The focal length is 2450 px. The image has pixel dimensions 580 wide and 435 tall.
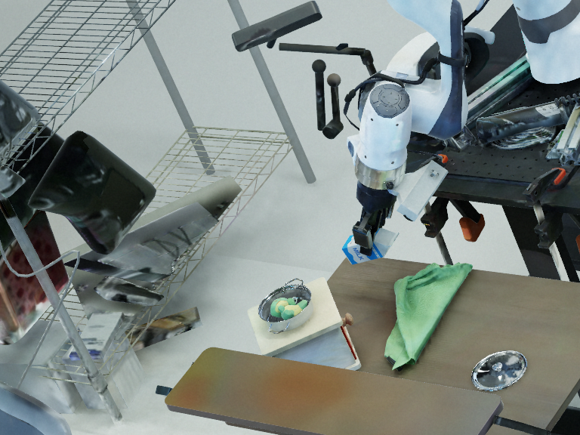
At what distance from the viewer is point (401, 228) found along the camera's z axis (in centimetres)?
587.4

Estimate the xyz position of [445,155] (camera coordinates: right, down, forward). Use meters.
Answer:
(0.292, -0.115, 4.592)

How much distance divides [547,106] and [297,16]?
498mm

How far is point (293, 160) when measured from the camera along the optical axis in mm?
6288

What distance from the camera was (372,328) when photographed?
4.377 m

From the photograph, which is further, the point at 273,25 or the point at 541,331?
the point at 273,25

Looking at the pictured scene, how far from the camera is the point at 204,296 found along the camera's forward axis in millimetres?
5939

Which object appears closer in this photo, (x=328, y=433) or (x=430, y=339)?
(x=328, y=433)

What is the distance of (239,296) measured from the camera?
588.7 centimetres

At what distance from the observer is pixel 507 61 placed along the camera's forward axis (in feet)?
15.787

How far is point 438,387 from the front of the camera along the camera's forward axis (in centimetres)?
397.3

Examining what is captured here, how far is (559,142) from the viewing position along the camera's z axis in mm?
4438

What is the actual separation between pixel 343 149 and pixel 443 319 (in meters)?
1.962

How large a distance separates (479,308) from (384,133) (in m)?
0.371

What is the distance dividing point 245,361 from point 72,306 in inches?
76.71

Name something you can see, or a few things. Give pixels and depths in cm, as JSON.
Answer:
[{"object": "green plush toy", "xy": [283, 303], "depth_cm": 428.1}, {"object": "silver pot lid", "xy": [508, 372], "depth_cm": 413.9}, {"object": "green cloth", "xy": [415, 311], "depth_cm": 434.9}]

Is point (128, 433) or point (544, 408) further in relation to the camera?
point (128, 433)

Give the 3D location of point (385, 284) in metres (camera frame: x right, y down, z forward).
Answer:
(0.174, 0.122, 4.467)
